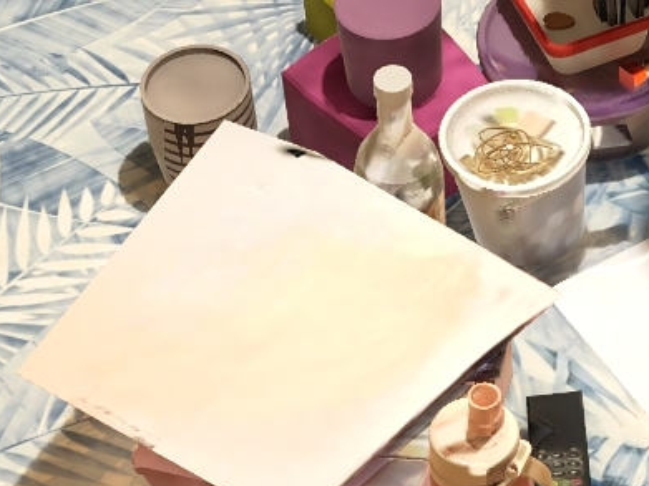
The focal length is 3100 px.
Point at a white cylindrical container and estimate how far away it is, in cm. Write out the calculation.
Pixel: (538, 201)
Endpoints: (440, 125), (583, 202)
Size in the image = √((583 − 440)² + (202 − 125)²) = 162 px
True size ≈ 12.7 cm
Depth = focal length × true size / size in the image = 3100 × 12.7 / 162 = 243.0 cm
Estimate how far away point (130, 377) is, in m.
2.209
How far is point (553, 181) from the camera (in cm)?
234.5
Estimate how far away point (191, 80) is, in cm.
245.7
